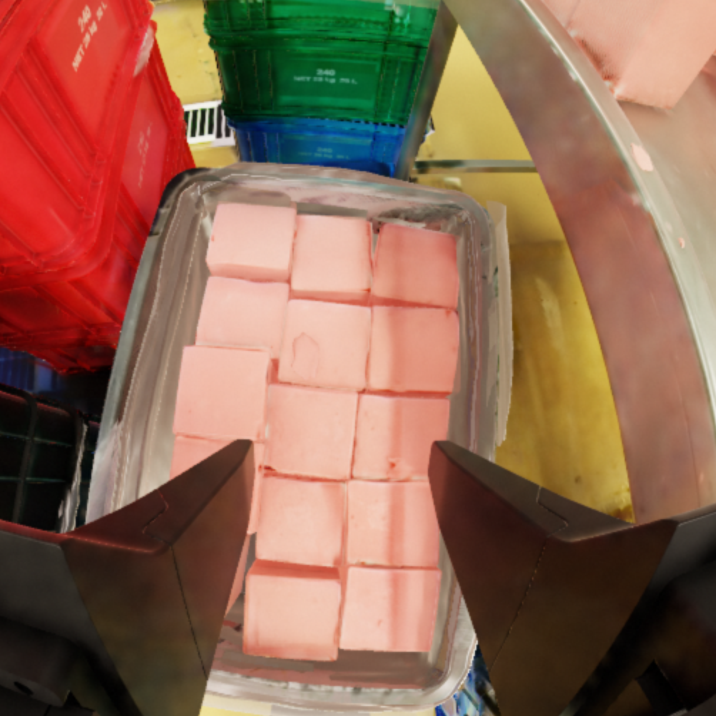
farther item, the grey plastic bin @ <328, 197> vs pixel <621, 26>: the grey plastic bin @ <328, 197>
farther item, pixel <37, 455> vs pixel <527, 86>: pixel <37, 455>
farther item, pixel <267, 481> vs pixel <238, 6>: pixel <238, 6>
